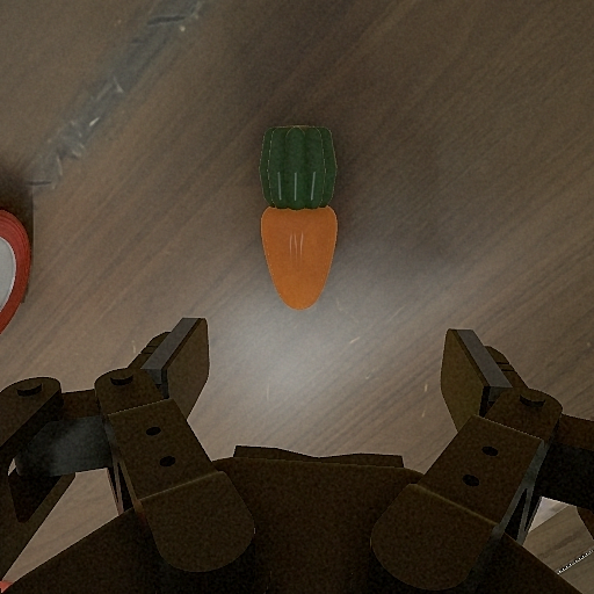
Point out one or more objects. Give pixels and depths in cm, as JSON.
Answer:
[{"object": "toy carrot", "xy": [308, 256], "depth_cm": 23.1}]

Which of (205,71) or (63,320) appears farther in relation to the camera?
(63,320)

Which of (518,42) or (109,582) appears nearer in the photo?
(109,582)

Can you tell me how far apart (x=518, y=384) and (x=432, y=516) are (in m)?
0.07

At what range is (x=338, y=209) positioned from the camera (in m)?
0.26

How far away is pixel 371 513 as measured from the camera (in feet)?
0.24

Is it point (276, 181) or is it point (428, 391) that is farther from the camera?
point (428, 391)

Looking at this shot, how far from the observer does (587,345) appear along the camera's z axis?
0.27 m

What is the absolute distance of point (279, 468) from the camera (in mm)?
82

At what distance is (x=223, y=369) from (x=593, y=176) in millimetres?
231

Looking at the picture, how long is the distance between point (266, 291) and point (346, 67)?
0.13 m

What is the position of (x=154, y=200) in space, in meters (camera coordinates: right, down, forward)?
(-0.080, -0.055, 0.267)

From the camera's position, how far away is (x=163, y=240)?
274 millimetres

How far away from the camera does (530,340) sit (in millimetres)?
273

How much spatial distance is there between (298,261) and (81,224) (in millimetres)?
135

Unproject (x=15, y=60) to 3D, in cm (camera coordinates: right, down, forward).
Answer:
(-14.9, -12.5, 25.0)

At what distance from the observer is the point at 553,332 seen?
0.27 meters

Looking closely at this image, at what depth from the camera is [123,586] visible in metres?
0.06
